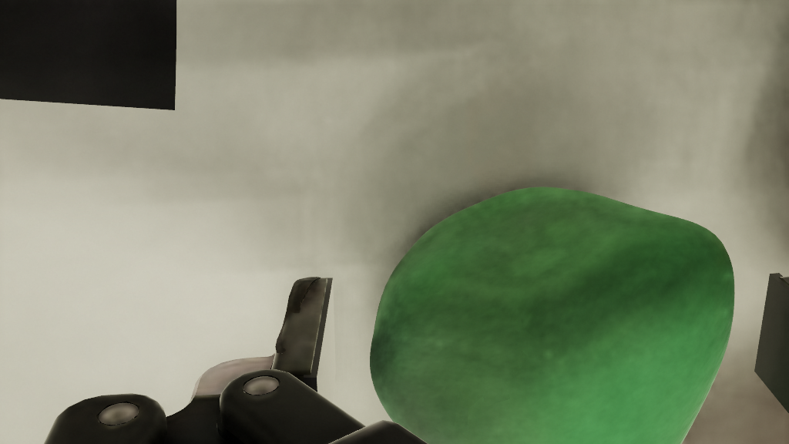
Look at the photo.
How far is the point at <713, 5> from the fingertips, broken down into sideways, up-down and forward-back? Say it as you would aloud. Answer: Thirty-six millimetres right, fifty-six millimetres up, eighteen millimetres forward
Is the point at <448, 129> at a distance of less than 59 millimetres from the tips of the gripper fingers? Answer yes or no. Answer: Yes
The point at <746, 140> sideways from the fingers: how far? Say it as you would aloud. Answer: Fifty millimetres right
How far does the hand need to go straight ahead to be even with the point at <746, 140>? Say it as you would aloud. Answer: Twenty-four millimetres
